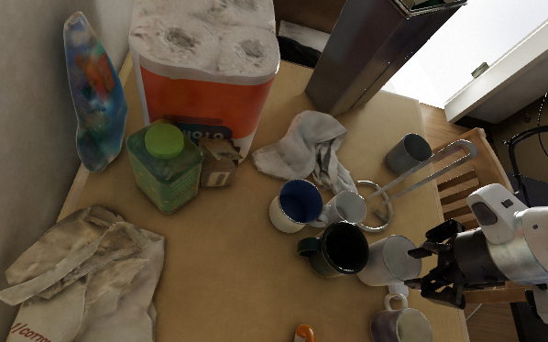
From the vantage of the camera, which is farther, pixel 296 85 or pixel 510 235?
pixel 296 85

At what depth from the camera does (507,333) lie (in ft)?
5.21

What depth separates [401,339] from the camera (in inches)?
24.16

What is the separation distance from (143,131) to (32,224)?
24.4 centimetres

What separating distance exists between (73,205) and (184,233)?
0.21m

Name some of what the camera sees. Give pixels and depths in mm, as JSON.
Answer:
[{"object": "green bottle", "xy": [180, 180], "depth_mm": 492}, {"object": "dark green mug", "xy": [343, 237], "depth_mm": 640}, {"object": "grey bin", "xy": [374, 56], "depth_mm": 613}, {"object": "cream cloth bag", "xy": [77, 292], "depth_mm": 424}, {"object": "white mug", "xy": [292, 209], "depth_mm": 678}]

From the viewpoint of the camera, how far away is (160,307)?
1.737 feet

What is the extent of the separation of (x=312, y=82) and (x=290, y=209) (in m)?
0.36

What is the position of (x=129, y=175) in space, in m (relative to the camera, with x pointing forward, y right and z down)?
(0.614, -0.295, 0.009)

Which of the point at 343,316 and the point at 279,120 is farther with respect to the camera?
the point at 279,120

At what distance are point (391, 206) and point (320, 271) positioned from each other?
10.82 inches

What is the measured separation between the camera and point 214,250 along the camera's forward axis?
59.7 centimetres

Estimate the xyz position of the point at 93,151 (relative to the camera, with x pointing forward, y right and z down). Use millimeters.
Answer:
(554, -332, -36)

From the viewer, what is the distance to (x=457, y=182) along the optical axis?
2.966 feet

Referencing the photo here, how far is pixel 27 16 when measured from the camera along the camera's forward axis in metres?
0.39

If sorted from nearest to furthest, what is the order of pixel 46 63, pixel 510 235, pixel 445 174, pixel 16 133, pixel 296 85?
pixel 510 235
pixel 16 133
pixel 46 63
pixel 296 85
pixel 445 174

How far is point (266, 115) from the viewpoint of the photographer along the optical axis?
781 millimetres

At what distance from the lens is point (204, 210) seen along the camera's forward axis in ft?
2.05
